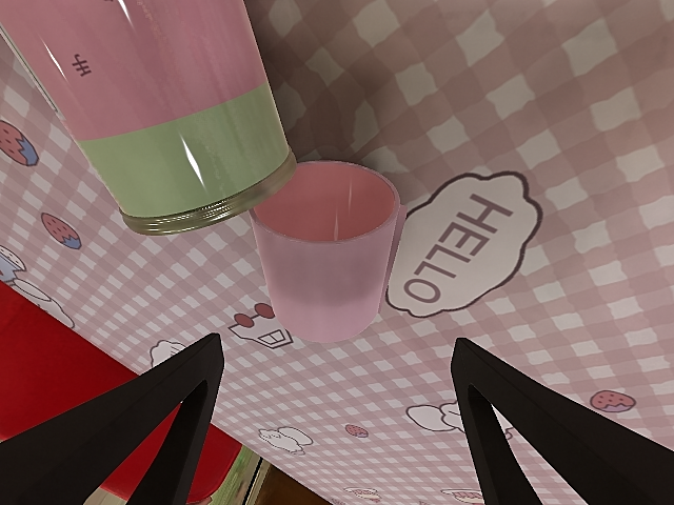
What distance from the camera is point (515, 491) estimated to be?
8.4 centimetres

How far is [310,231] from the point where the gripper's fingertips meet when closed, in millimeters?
80

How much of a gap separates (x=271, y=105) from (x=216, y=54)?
26 millimetres

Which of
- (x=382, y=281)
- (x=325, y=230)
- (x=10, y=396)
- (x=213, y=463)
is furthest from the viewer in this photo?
(x=213, y=463)

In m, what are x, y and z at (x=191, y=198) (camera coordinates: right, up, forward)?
(-0.045, 0.017, 0.104)

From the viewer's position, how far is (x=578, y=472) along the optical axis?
0.057m

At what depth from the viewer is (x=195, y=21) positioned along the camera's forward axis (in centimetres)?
8.6

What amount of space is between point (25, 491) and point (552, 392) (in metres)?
0.093

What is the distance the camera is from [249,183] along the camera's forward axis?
4.34 inches

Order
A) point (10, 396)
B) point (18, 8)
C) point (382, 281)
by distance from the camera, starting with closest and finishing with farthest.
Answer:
point (18, 8), point (382, 281), point (10, 396)

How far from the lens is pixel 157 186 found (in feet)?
0.330

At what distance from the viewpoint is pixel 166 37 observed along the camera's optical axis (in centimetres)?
8.3

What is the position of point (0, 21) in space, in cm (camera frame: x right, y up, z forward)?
(-8.1, 5.6, 8.1)

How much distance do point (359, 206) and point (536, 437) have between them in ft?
0.380

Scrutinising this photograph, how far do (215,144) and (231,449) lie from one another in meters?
0.638

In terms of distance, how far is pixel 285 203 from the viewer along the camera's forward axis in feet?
0.521

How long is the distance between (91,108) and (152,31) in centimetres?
2.6

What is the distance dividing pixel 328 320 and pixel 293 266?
0.033 metres

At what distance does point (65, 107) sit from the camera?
0.297ft

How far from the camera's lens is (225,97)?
3.81 inches

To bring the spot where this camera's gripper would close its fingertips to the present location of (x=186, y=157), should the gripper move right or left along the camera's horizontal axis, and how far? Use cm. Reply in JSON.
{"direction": "left", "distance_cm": 4.4}

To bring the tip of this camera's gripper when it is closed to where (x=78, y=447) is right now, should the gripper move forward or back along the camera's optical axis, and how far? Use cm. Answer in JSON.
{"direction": "back", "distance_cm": 6.0}

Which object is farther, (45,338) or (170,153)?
(45,338)

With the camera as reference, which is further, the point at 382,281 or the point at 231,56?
the point at 382,281

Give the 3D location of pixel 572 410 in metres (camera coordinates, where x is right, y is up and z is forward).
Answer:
(0.046, -0.031, 0.066)

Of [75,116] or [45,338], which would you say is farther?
[45,338]

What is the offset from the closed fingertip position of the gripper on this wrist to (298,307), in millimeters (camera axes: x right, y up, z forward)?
(-16, 10, 25)
